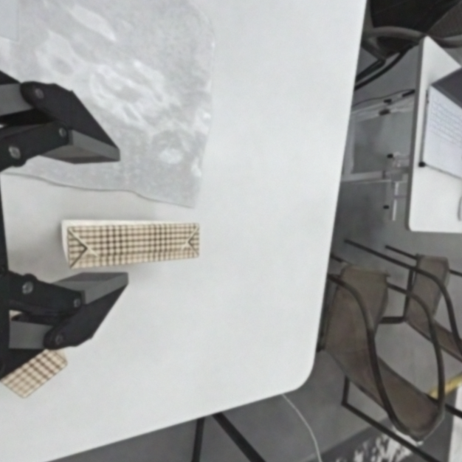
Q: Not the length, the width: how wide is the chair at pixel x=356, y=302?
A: 0.649 m.
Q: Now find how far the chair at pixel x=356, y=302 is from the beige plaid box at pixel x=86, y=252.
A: 1.252 m.
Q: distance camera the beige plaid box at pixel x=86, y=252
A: 0.203 m.
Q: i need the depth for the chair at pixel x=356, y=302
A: 1.263 m.
